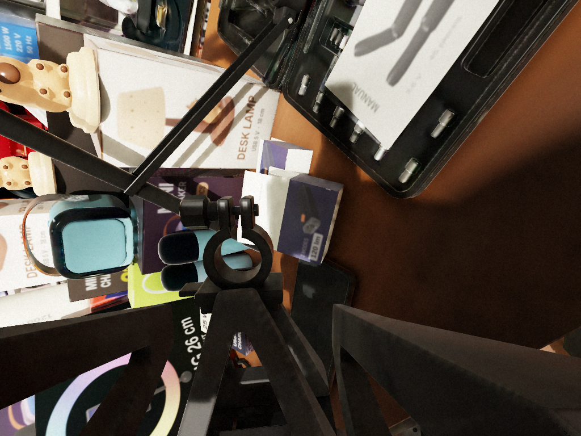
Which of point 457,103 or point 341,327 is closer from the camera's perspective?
point 341,327

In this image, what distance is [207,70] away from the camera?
0.981ft

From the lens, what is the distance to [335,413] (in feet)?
1.032

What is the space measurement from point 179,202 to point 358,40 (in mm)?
214

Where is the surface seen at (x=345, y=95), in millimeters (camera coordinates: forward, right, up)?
(237, 46, 103)

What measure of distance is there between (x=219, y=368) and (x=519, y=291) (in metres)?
0.182

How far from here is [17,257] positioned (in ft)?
1.214

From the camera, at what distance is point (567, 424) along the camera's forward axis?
0.059 ft

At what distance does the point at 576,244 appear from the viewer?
0.503 ft

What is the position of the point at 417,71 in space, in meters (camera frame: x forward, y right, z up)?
(0.191, 0.086, 0.099)

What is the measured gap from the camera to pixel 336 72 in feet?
0.793

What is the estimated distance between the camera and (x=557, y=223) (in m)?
0.159

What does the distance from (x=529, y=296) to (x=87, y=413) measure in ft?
1.703

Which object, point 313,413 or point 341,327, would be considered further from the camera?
point 313,413

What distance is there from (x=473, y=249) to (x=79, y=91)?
321 mm

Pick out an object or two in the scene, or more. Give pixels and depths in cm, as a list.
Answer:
- blue cube speaker [103,250]: 33.2 cm
- black ring light stand [233,74]: 24.2 cm
- black clamp mount [219,273]: 11.1 cm
- table lamp [84,105]: 23.4 cm
- white instruction sheet [392,68]: 20.5 cm

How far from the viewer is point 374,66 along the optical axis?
0.710ft
